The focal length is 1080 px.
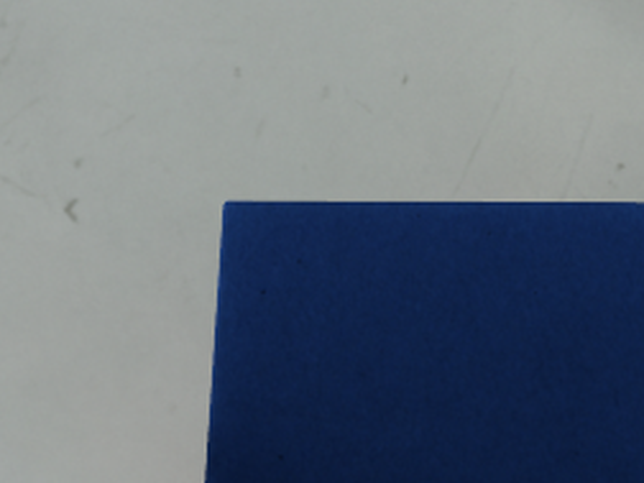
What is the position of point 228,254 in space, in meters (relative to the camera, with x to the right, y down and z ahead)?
(-0.009, 0.001, 0.104)

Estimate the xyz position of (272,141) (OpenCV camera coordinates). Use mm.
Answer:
(-12, -24, 270)

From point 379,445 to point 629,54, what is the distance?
0.195 m

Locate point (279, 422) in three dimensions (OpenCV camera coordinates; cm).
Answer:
(-0.4, 1.6, 9.8)

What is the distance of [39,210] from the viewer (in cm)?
27.1

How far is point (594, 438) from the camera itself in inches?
3.73

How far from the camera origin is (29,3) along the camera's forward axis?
28.9 centimetres

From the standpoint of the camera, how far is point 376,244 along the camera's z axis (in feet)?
0.336

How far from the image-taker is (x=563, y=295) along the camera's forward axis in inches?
3.89

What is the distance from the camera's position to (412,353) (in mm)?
99

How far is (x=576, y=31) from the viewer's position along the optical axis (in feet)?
0.884

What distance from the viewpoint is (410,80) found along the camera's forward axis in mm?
271

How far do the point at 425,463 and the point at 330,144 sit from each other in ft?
0.583

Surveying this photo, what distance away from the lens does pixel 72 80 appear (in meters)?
0.281
